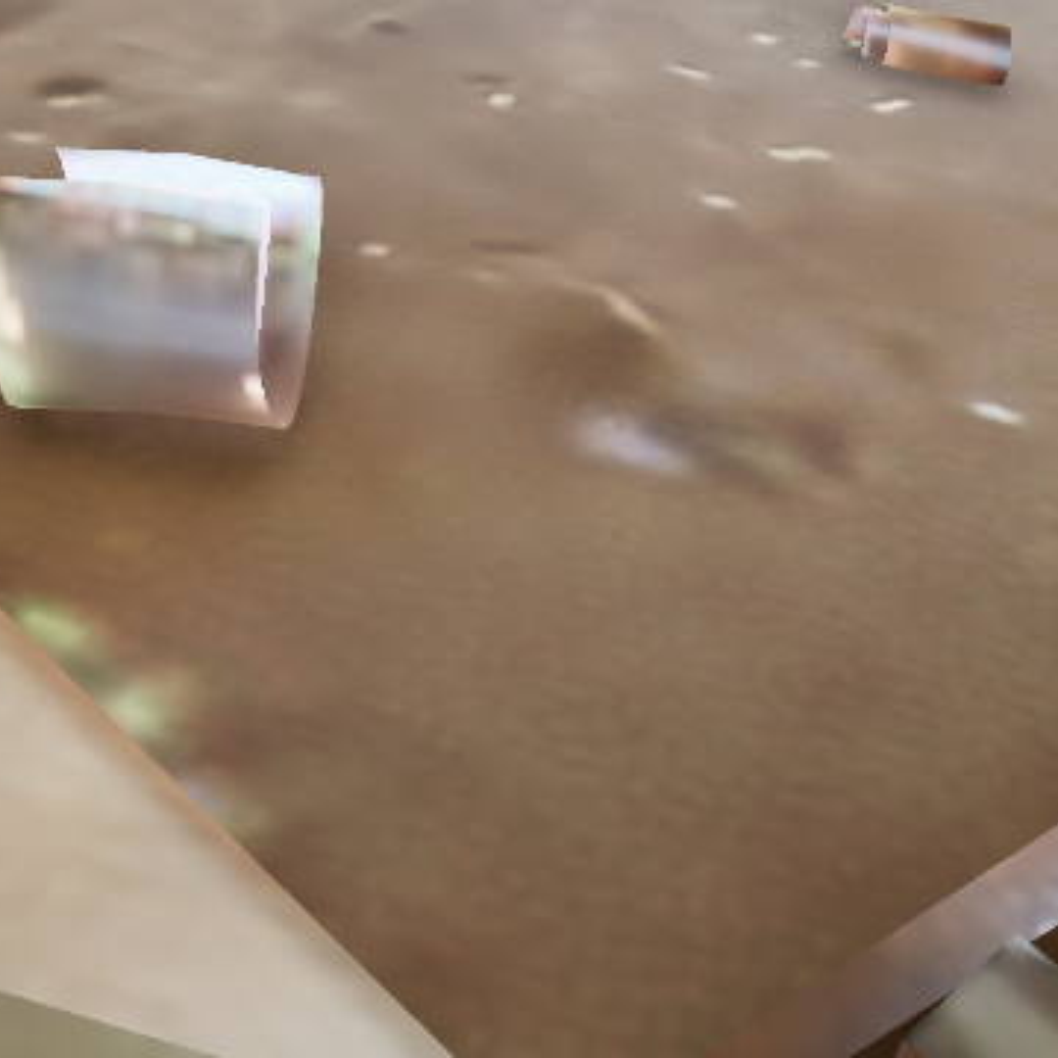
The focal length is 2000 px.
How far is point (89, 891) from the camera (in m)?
0.080
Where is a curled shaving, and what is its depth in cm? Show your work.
Pixel: (915, 39)
Opposite edges: (846, 29), (1010, 56)
Apparent size = √((1010 − 846)² + (56 − 29)²) = 166 px
Actual size ≈ 2.6 cm
Distance from the camera = focal length × actual size / apparent size = 2000 × 2.6 / 166 = 31.3 cm
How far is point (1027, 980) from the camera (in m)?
0.104
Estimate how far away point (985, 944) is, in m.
0.111
